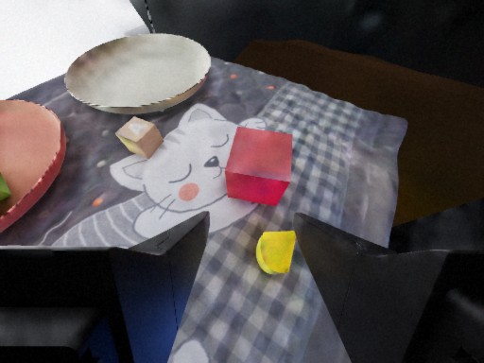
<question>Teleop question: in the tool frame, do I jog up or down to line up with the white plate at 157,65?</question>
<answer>up</answer>
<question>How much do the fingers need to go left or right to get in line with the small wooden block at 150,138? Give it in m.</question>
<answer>left 0.104</answer>
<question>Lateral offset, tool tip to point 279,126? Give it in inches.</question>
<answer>right 1.8</answer>
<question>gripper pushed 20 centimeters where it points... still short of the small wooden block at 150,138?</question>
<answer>no</answer>
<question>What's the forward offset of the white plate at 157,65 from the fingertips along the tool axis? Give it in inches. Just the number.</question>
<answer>9.2</answer>
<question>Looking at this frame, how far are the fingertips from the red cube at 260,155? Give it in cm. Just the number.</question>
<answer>5.3</answer>
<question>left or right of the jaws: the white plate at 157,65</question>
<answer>left</answer>
